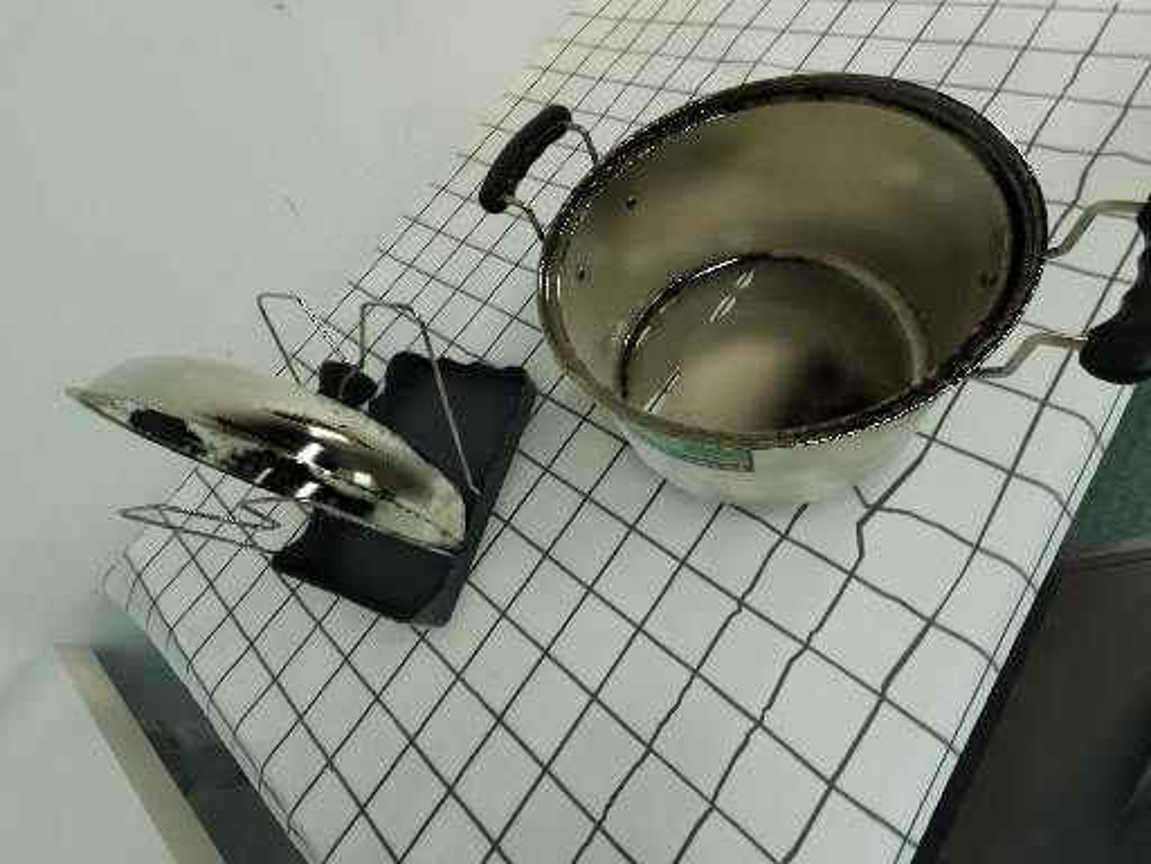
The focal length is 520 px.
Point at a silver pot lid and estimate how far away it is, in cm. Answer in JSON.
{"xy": [230, 410], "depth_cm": 21.5}
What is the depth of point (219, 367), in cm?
23.2
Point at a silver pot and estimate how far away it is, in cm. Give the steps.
Location: (909, 255)
Endpoints: (798, 74), (849, 488)
Apparent size = sqrt((849 - 798)**2 + (488 - 74)**2) = 417 px
True size ~ 22.9 cm
Distance = focal length * true size / apparent size = 520 * 22.9 / 417 = 28.6 cm
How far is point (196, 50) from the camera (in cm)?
39.1
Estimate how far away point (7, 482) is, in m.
0.407
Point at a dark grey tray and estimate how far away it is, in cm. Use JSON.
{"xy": [488, 399], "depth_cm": 42.4}
